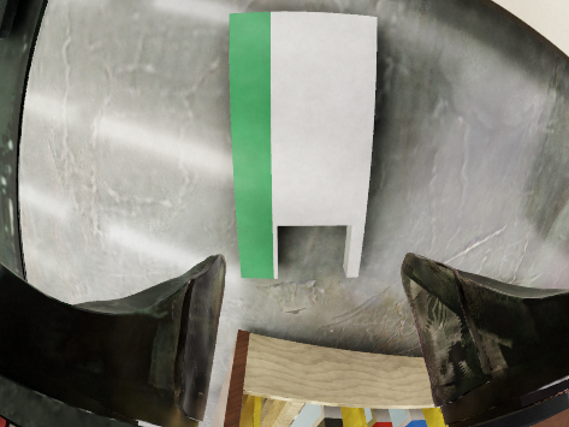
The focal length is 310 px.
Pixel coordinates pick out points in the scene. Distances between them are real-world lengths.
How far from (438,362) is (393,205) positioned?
96mm

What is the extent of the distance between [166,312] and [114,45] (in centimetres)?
14.4

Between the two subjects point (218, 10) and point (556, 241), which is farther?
point (556, 241)

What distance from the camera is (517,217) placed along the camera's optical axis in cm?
17.2

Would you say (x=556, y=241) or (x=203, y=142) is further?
(x=556, y=241)

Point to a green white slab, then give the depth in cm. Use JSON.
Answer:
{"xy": [302, 125], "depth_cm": 14.0}

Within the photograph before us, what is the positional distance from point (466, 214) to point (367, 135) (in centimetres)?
9.0

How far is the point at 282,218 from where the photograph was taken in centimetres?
15.9

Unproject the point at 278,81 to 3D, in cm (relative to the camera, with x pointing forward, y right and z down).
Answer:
(13.1, -0.3, -6.0)

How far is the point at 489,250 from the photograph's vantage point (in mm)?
182

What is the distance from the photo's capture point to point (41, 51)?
0.128 metres

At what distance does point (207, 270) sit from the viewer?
10.5 cm

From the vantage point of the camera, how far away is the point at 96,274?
19.1 centimetres

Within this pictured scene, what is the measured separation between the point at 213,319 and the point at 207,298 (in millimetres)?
13

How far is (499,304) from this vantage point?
0.066 metres

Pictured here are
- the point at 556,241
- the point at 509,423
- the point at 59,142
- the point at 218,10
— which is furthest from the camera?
the point at 556,241

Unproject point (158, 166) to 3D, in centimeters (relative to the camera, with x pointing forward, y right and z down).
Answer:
(16.0, -7.0, -2.6)

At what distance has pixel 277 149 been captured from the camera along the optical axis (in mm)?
144
